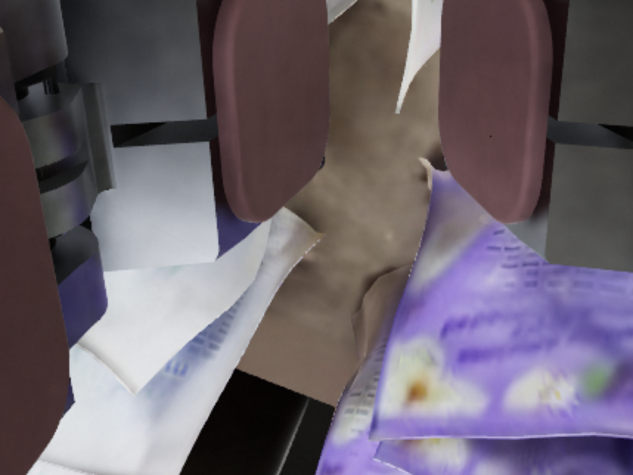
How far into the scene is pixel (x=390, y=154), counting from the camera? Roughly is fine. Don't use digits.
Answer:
forty centimetres
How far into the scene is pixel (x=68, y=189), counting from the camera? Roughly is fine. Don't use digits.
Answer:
nine centimetres
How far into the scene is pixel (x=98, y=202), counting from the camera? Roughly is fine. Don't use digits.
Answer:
eleven centimetres
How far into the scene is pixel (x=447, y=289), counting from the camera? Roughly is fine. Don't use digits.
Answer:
twenty-six centimetres
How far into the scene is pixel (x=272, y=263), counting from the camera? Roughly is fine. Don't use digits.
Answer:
thirty-eight centimetres
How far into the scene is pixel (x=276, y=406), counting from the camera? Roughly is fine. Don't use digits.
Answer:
eighty-six centimetres
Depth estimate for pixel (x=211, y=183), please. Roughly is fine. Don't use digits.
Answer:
eleven centimetres
